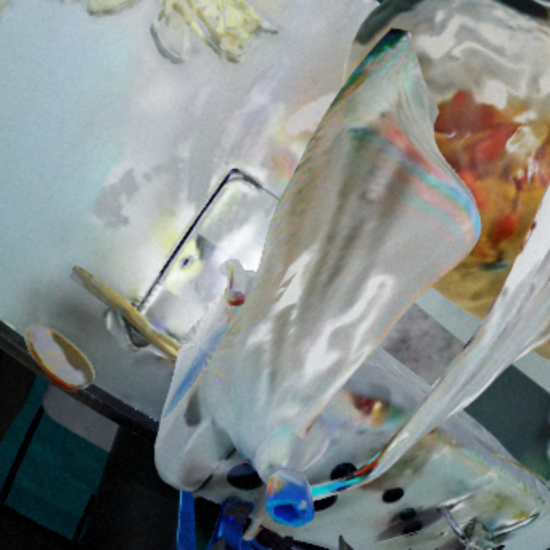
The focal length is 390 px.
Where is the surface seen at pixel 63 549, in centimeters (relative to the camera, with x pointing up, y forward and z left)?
(-72.0, 74.9, 55.6)

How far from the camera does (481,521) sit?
0.579 ft

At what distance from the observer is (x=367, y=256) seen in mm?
132

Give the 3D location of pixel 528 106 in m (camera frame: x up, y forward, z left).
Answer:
(0.107, 0.198, -0.162)

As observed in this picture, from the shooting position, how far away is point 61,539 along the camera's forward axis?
75.7 cm

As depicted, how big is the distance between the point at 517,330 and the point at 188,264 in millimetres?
275

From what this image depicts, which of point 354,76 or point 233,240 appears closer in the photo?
point 354,76

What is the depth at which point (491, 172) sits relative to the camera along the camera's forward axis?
0.708 ft

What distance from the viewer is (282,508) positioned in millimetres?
113

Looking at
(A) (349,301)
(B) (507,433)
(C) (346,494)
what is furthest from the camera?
(B) (507,433)

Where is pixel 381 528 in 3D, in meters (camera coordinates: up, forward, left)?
(-0.129, 0.166, -0.054)

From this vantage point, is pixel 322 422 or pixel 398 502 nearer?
pixel 322 422

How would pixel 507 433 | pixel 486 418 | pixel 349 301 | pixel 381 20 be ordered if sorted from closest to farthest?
1. pixel 349 301
2. pixel 381 20
3. pixel 507 433
4. pixel 486 418

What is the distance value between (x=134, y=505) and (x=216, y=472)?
0.406 metres

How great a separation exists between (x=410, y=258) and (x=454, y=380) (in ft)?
0.160

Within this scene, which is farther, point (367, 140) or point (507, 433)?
point (507, 433)

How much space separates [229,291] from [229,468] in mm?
76

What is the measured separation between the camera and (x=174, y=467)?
0.456 feet

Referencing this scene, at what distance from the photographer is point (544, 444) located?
0.221 metres

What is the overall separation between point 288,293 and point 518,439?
24.6 cm

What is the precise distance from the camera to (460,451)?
6.22 inches

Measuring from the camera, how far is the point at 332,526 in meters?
0.162

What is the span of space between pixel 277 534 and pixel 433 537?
0.090 metres
